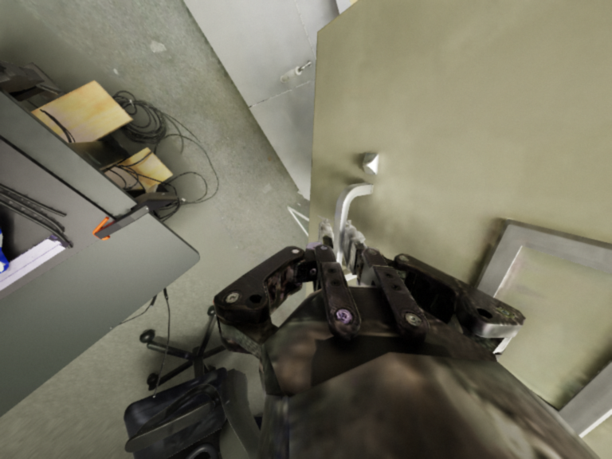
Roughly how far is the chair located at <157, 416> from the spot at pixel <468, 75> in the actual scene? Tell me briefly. Just about 137cm.
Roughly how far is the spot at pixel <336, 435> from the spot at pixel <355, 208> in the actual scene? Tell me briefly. Just about 17cm.
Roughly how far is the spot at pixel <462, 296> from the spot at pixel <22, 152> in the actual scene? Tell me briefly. Just about 56cm.
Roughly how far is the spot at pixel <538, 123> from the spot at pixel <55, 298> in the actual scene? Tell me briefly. Just about 68cm.
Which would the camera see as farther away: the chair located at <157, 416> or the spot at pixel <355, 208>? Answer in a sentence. It's the chair located at <157, 416>.
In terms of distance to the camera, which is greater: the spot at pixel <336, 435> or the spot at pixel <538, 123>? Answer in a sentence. The spot at pixel <538, 123> is the farther one.
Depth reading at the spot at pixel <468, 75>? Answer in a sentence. It's 10cm away.
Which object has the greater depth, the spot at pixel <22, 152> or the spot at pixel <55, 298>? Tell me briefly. Looks like the spot at pixel <55, 298>.
